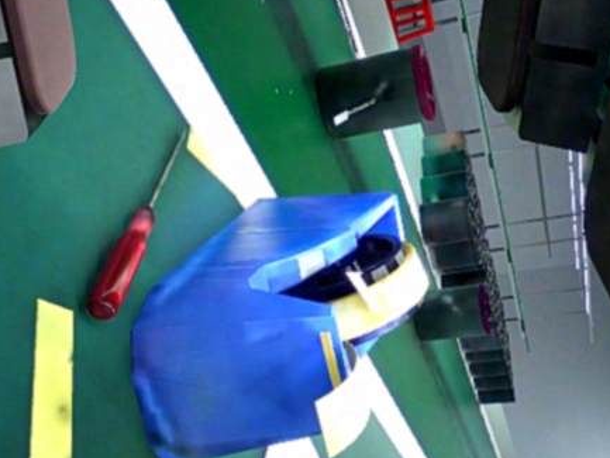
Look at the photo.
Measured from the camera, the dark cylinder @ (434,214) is 113.5 cm away.
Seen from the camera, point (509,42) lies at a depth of 11.6 cm.
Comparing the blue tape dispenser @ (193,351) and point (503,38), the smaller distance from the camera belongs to point (503,38).
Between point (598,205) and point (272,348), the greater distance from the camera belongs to point (272,348).
